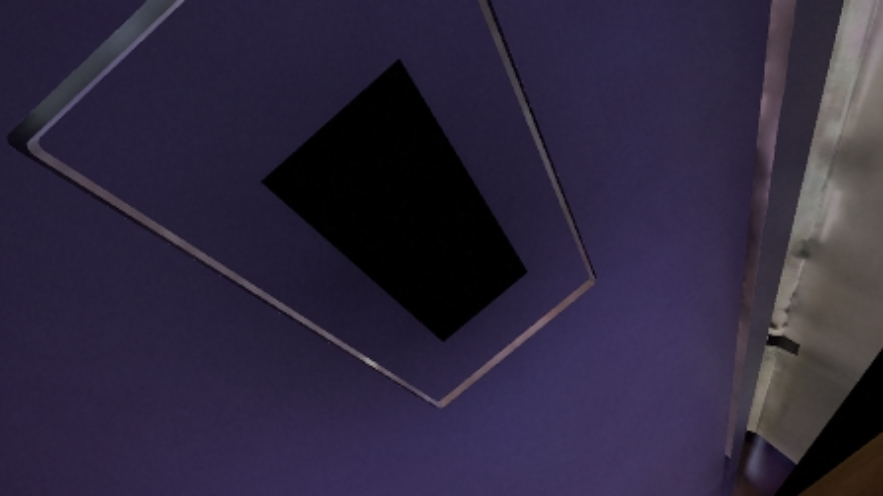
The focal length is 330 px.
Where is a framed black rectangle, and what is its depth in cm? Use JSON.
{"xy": [356, 180], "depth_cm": 7.4}
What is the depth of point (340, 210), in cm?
7.6
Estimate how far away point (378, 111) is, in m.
0.068
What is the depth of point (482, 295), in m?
0.108
